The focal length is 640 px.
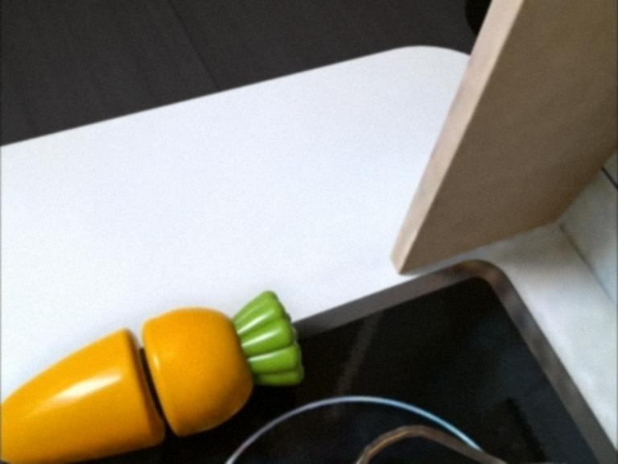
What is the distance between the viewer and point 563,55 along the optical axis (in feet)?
0.516

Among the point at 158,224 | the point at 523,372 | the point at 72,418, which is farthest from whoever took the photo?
the point at 158,224

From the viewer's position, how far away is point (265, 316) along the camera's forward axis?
189mm

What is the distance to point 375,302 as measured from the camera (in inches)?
9.17

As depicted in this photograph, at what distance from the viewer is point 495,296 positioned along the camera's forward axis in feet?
0.781

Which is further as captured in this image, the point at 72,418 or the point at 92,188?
the point at 92,188

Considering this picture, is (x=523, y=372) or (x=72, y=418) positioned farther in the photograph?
(x=523, y=372)

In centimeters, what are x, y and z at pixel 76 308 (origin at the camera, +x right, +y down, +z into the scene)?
(-8.2, 2.7, 22.7)

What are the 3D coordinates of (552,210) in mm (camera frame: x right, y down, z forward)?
(95, -8, 249)

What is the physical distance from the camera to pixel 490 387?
220 mm

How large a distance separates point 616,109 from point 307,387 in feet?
0.431

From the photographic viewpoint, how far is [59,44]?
1.045 m

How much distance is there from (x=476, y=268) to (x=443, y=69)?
0.108m

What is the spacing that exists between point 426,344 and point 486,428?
0.034 metres

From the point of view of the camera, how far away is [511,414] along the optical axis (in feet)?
0.707

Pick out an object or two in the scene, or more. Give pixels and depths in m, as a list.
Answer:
- toy carrot (97, 409): 0.173 m

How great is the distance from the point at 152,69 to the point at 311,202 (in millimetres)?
854

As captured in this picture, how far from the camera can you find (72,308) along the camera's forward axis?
227 millimetres
